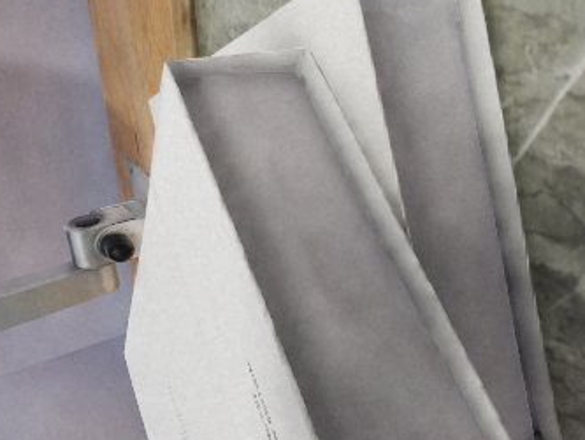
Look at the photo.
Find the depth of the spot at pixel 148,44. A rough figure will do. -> About 0.40 meters
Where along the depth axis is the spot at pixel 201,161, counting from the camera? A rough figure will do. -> About 0.13 meters
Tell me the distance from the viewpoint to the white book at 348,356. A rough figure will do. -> About 0.13 meters
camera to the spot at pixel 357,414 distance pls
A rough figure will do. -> About 0.12 meters
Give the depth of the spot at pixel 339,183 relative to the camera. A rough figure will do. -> About 0.15 meters
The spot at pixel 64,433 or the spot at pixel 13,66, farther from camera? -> The spot at pixel 64,433
